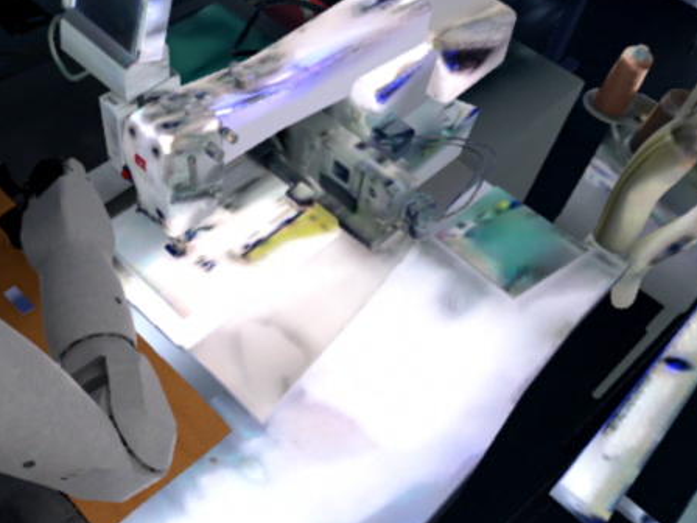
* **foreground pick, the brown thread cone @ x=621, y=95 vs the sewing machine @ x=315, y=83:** the sewing machine
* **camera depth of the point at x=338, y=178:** 1.32 m
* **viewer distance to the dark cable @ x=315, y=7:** 1.37 m
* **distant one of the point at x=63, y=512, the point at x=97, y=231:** the point at x=63, y=512
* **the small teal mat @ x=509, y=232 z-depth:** 1.42 m
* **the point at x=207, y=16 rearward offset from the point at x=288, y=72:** 0.55 m
